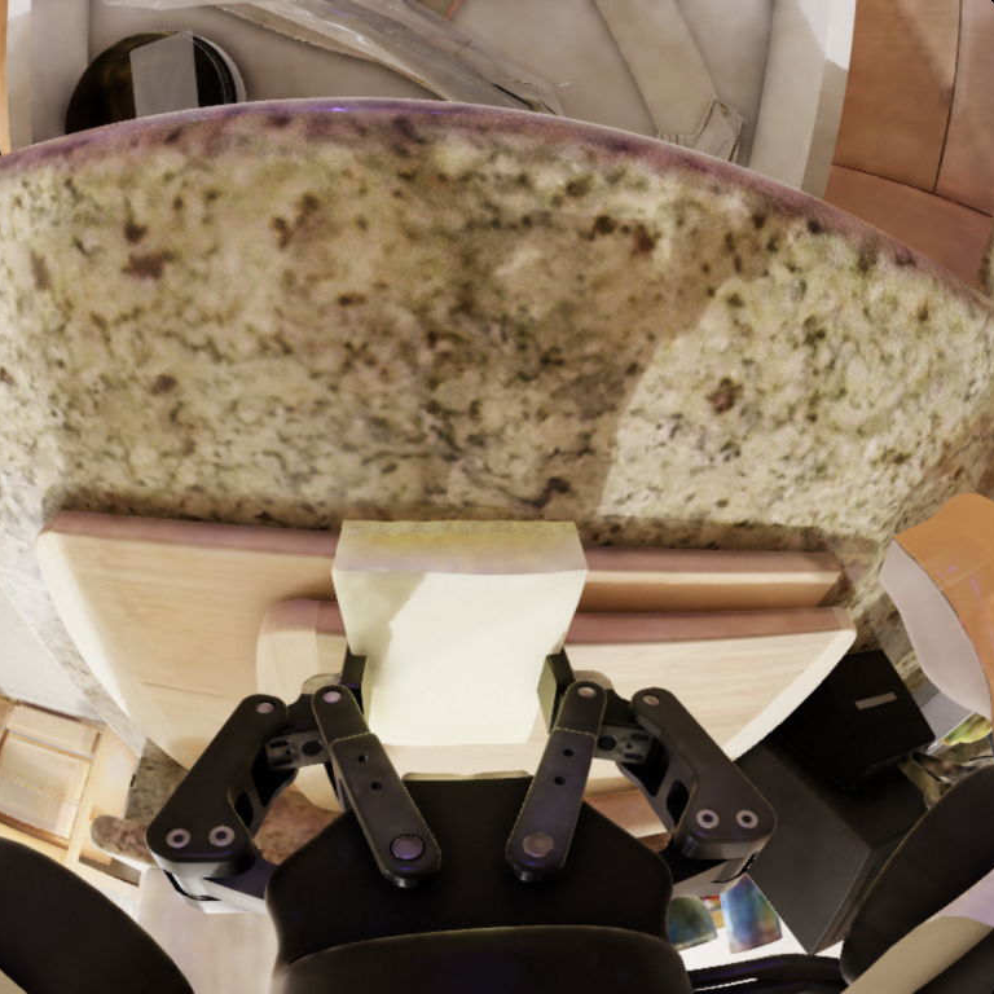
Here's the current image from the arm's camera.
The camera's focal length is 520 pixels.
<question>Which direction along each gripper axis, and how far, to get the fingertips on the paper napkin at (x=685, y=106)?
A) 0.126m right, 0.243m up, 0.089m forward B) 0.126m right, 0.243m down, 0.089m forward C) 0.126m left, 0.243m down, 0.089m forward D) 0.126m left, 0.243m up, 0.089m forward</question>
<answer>A)</answer>
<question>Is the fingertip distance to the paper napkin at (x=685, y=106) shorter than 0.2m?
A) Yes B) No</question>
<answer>B)</answer>
